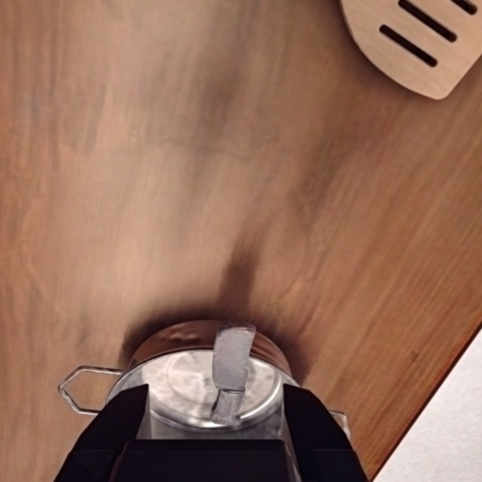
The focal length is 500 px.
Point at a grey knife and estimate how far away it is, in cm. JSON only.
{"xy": [228, 346], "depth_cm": 20.4}
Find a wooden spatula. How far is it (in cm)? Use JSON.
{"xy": [372, 6], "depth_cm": 16.3}
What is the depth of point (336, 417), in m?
0.291
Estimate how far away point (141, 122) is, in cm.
19.4
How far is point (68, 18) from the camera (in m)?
0.174
